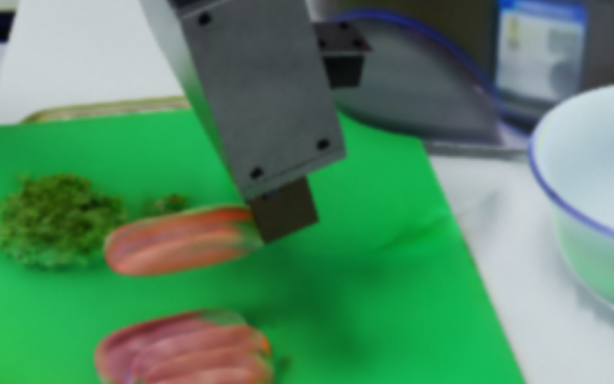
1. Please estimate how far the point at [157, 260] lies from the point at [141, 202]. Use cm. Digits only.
15.5
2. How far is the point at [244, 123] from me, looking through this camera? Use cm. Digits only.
48.7
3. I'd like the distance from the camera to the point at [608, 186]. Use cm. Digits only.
72.8
